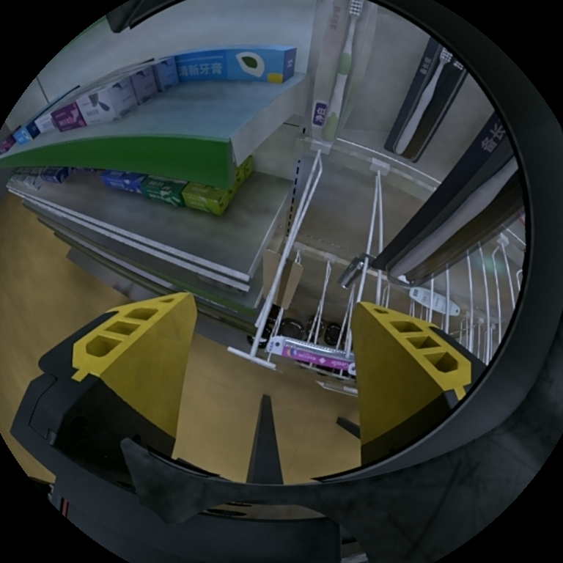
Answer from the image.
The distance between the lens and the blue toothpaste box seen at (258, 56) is 151 millimeters.
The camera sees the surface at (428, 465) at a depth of 11 millimeters.
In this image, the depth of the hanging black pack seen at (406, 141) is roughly 215 millimeters.
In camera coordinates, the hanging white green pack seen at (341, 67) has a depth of 133 millimeters.
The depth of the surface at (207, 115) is 142 millimeters.
